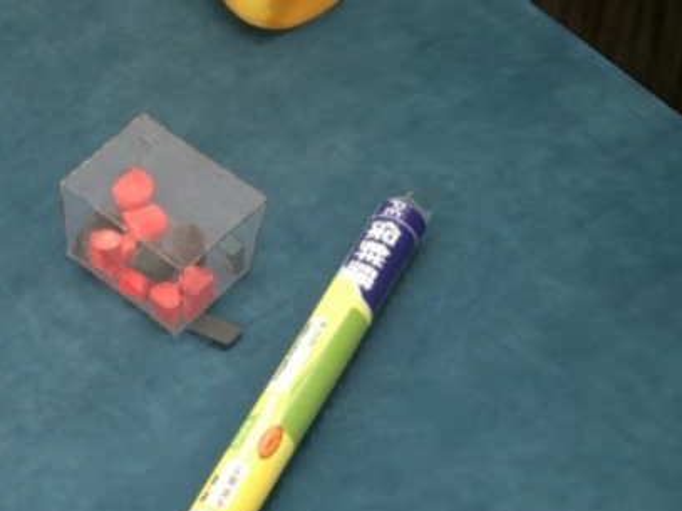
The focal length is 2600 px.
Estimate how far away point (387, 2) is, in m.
1.89
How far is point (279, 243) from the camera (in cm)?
176.2
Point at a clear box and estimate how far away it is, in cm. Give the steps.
Location: (155, 257)
Opposite edges: (83, 163), (237, 279)
Size in the image = √((237 - 83)² + (279 - 163)²) = 193 px
Actual size ≈ 12.9 cm
Depth = focal length × actual size / size in the image = 2600 × 12.9 / 193 = 173.8 cm
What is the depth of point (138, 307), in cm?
173.4
